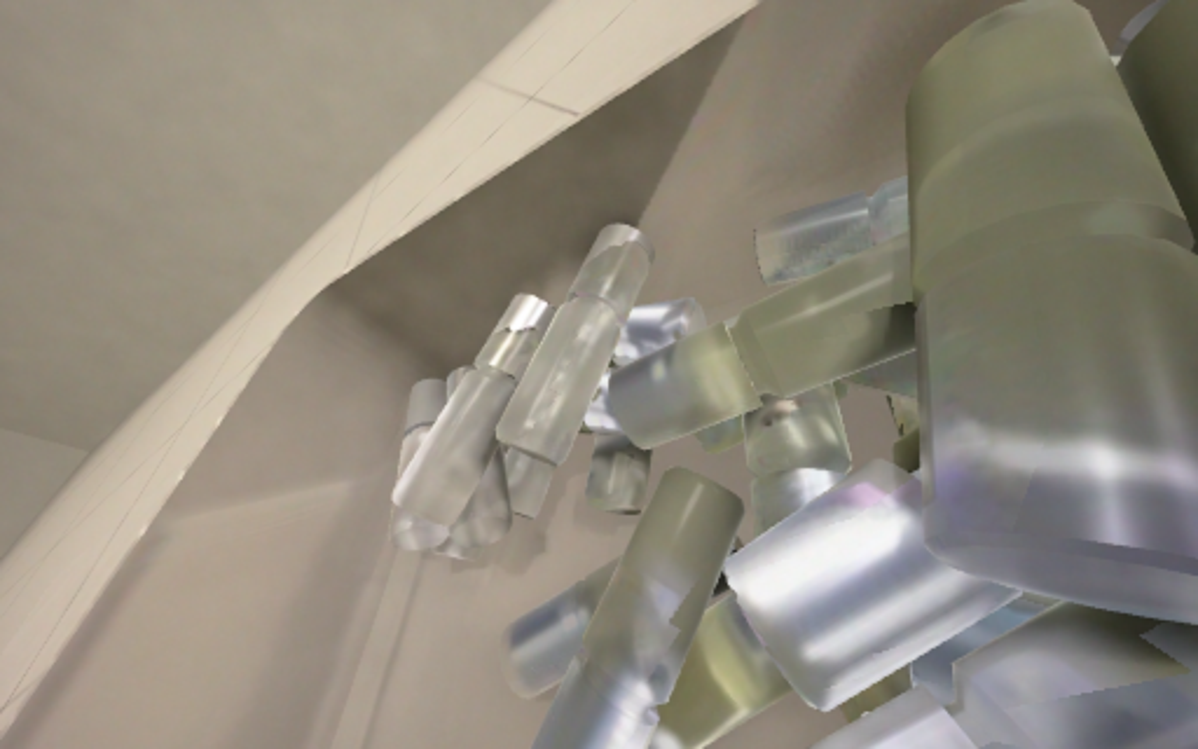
how far between the vial located at 541,413 and the bottle located at 700,520
(in centimetres)
=> 4 centimeters.
How much jaw opening does the vial located at 541,413 require, in centimetres?
=> 2 centimeters.
